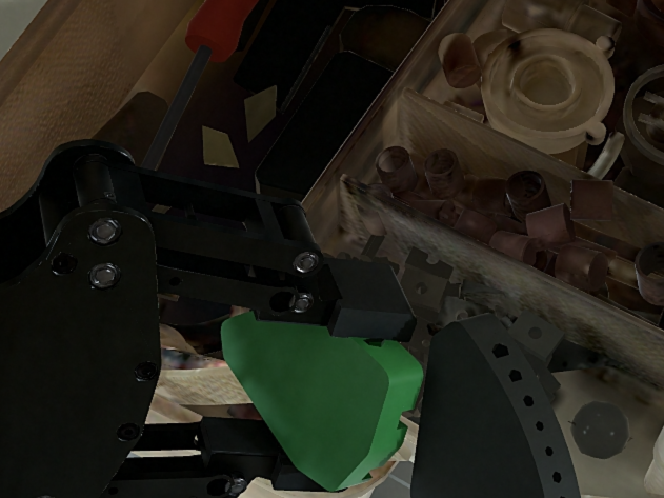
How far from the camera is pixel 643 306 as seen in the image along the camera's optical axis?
0.456 m

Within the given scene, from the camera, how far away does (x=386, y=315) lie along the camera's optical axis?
30.3 cm

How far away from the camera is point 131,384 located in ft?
0.959

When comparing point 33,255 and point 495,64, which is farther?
point 495,64

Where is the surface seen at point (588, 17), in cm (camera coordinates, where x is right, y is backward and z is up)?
(8.5, -48.4, 7.7)

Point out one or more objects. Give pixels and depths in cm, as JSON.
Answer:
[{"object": "round plastic container", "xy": [663, 70], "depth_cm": 46.8}, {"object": "cream plastic cap", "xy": [567, 98], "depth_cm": 47.2}]

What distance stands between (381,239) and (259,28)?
17.3 cm

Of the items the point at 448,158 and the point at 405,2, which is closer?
the point at 448,158

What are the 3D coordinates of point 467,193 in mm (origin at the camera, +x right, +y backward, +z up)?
(43, -467, 18)

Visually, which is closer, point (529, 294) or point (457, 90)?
point (529, 294)

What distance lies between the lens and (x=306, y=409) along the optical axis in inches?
12.44

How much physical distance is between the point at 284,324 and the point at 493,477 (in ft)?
0.186

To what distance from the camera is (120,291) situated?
0.278m

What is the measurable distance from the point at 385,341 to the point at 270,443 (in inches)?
1.56

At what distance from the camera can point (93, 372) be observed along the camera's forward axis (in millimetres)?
288

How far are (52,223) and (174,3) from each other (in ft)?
1.091

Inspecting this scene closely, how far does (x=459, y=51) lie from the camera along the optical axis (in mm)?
473

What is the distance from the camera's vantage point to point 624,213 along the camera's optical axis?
1.466ft
